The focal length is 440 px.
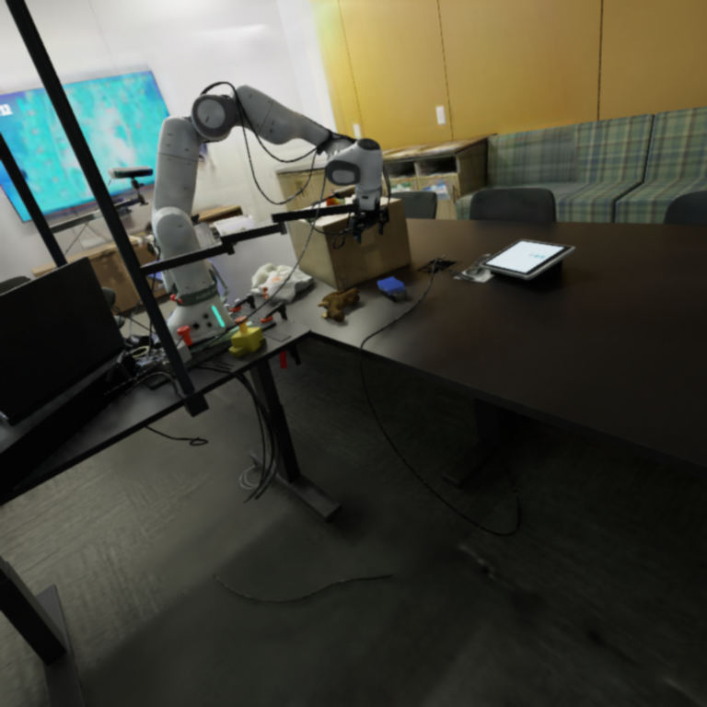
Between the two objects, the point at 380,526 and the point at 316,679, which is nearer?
the point at 316,679

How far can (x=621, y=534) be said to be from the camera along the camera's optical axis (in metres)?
1.42

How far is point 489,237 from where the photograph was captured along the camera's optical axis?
6.425 feet

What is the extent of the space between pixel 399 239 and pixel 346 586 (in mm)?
1305

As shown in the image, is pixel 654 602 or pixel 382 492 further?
pixel 382 492

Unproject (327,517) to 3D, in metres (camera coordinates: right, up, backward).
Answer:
(-0.096, -0.601, -1.621)

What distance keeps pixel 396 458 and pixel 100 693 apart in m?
1.26

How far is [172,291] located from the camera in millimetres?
1549

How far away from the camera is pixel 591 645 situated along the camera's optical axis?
3.839ft

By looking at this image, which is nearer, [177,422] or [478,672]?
[478,672]

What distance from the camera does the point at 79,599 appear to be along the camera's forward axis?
1.65 metres

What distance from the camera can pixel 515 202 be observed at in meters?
2.14

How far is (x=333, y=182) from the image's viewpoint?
138.2 centimetres

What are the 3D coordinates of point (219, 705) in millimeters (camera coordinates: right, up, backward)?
(-375, -985, -1240)

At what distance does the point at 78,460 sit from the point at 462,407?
160.3cm

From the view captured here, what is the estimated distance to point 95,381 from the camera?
1.19 meters

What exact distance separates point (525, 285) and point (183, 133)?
1117 millimetres
